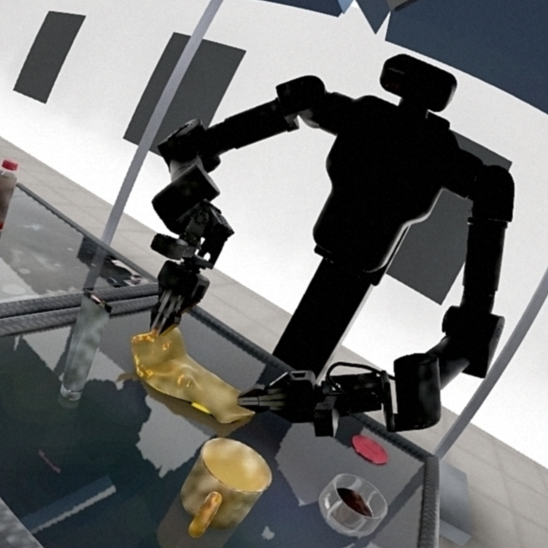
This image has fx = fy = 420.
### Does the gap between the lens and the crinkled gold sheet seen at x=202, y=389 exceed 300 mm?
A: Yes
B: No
A

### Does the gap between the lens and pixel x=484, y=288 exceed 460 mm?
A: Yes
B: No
A

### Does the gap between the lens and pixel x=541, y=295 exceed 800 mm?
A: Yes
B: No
A

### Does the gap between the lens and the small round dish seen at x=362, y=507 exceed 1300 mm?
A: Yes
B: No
B

